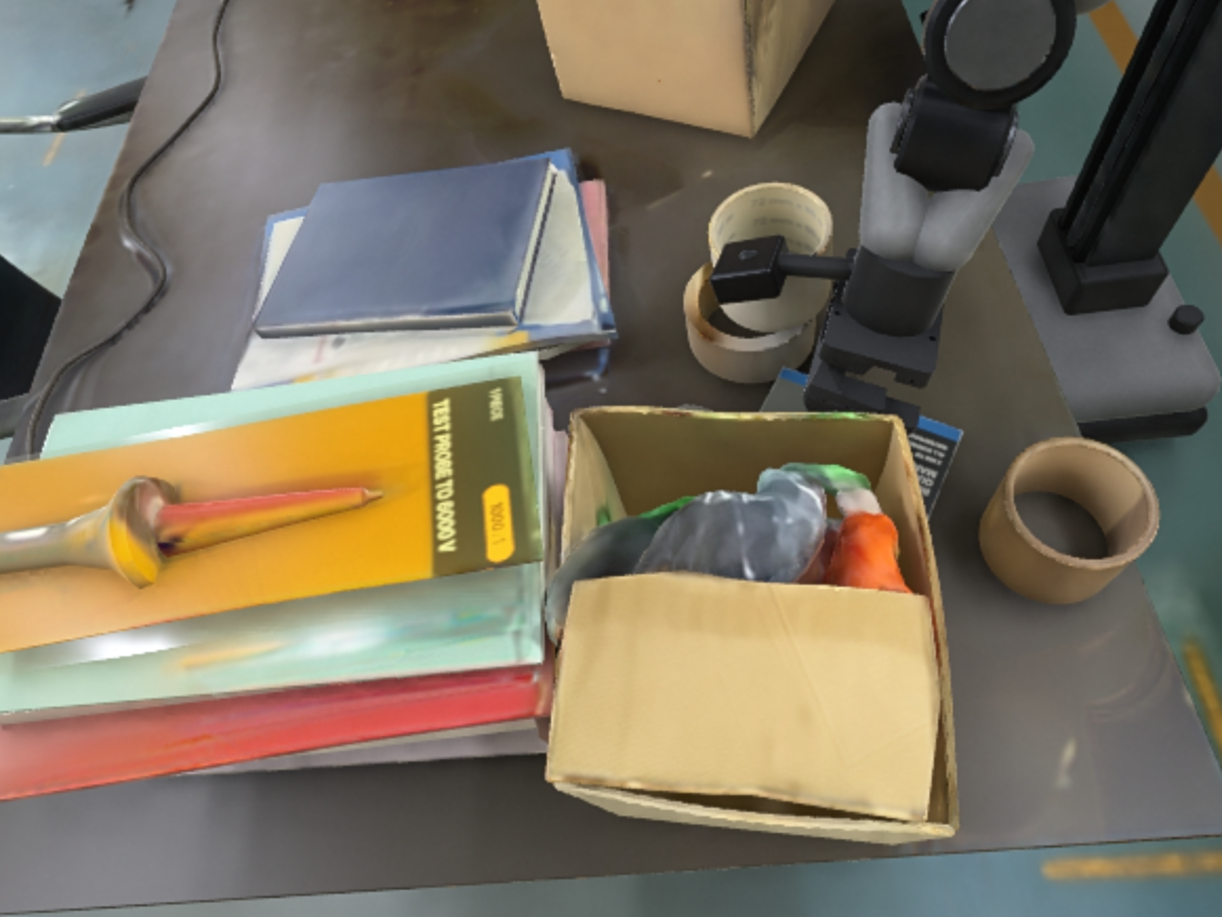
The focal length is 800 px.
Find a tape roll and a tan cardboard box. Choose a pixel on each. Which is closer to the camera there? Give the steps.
Tape roll: at (1103, 495), depth ~ 52.8 cm
Tan cardboard box: at (665, 676), depth ~ 37.3 cm
Compare the depths: 37.3 < 52.8
Closer to the camera: tan cardboard box
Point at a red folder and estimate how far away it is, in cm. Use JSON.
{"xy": [49, 756], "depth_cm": 43.4}
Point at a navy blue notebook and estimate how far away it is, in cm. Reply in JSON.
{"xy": [425, 270], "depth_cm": 67.7}
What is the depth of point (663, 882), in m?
1.147
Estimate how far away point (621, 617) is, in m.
0.384
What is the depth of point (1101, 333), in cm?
125.3
